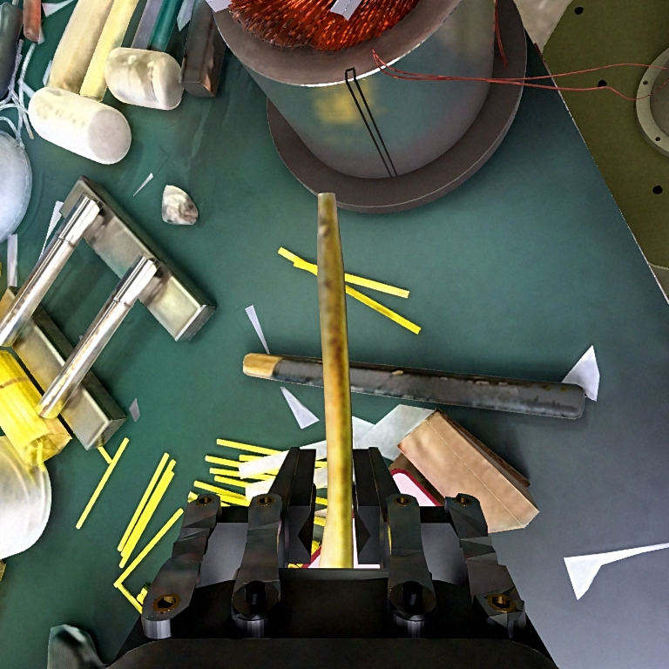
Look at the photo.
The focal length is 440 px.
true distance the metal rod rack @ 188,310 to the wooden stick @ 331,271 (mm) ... 226
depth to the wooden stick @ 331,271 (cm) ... 20.8
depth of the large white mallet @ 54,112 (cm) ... 41.6
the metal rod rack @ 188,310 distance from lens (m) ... 0.393
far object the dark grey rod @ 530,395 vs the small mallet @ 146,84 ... small mallet
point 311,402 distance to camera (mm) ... 376
